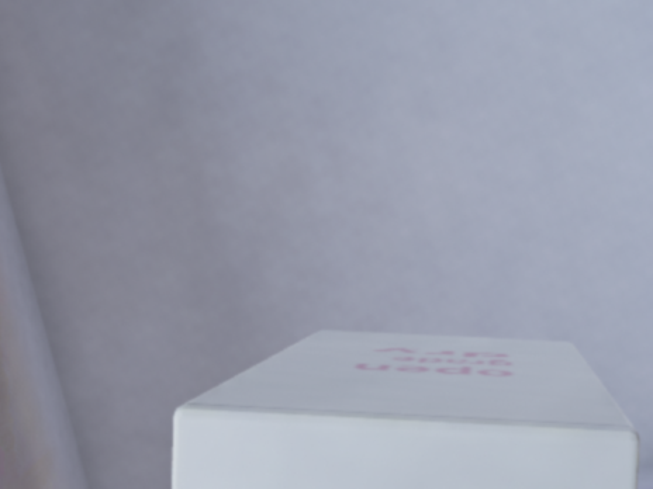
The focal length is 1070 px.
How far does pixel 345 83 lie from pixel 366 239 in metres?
0.047

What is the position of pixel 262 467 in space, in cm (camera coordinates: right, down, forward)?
(-0.4, 1.6, 7.6)

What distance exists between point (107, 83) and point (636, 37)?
6.22 inches

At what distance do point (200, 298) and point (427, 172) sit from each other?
0.080 metres

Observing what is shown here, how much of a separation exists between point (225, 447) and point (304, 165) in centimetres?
25.5

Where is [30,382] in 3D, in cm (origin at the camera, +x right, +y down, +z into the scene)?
(-8.5, 4.1, 32.0)

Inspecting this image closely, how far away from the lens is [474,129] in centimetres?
32.3

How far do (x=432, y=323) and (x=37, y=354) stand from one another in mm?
119

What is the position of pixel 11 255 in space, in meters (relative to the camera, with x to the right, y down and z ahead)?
(-0.092, 0.004, 0.329)

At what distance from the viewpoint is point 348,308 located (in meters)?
0.332

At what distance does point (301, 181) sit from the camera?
1.079 feet

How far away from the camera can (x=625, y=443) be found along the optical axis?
72mm

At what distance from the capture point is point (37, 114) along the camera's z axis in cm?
33.3

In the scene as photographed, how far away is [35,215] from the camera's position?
336mm

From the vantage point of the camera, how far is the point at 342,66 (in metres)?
0.324

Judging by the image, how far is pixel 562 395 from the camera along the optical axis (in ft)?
0.285

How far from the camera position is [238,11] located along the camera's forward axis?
0.325 metres
